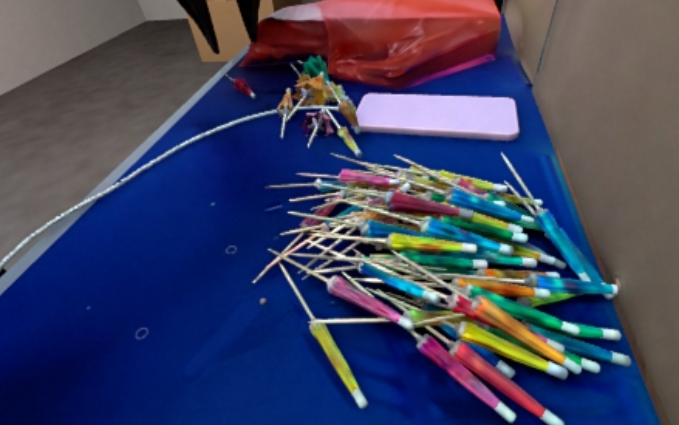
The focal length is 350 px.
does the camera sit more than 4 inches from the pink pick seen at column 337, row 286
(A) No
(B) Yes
(B) Yes
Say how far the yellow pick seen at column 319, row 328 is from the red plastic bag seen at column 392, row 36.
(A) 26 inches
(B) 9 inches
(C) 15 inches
(C) 15 inches
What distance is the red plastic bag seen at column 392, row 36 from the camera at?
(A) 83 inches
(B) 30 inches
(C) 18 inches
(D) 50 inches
(C) 18 inches
